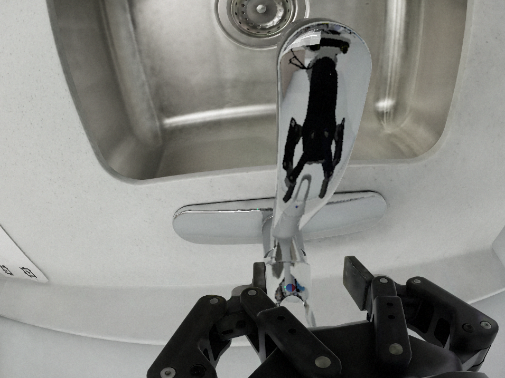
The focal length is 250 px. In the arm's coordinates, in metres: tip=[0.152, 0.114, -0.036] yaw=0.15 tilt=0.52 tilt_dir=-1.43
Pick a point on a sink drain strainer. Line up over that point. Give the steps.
Sink drain strainer: at (264, 13)
Going straight down, the gripper lands at: (297, 231)
Gap right in the image ≈ -0.014 m
Gap up in the image ≈ 0.156 m
Image right, in the arm's axes = (cos(yaw), sin(yaw)) = (cos(0.15), sin(0.15)) = (0.989, 0.149)
Image up, in the arm's axes = (-sin(yaw), cos(yaw)) = (-0.149, 0.989)
Move = gap right · image right + gap up · image up = -0.014 · (0.989, 0.149) + 0.156 · (-0.149, 0.989) = (-0.037, 0.152) m
Target = tip + move = (0.152, 0.114) + (-0.037, 0.152) = (0.115, 0.266) m
Distance to move = √((-0.037)² + 0.152²) = 0.156 m
Lined up to begin with (within 0.02 m)? 0.156 ≥ 0.02, so no
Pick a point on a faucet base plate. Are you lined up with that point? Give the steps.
Faucet base plate: at (241, 228)
Going straight down, the gripper lands at: (297, 231)
Gap right in the image ≈ -0.048 m
Gap up in the image ≈ -0.058 m
Image right, in the arm's axes = (cos(yaw), sin(yaw)) = (cos(0.15), sin(0.15)) = (0.989, 0.149)
Image up, in the arm's axes = (-sin(yaw), cos(yaw)) = (-0.149, 0.989)
Move = gap right · image right + gap up · image up = -0.048 · (0.989, 0.149) + (-0.058) · (-0.149, 0.989) = (-0.039, -0.065) m
Target = tip + move = (0.152, 0.114) + (-0.039, -0.065) = (0.113, 0.049) m
Distance to move = √((-0.039)² + (-0.065)²) = 0.076 m
Lined up (within 0.02 m)? 0.076 ≥ 0.02, so no
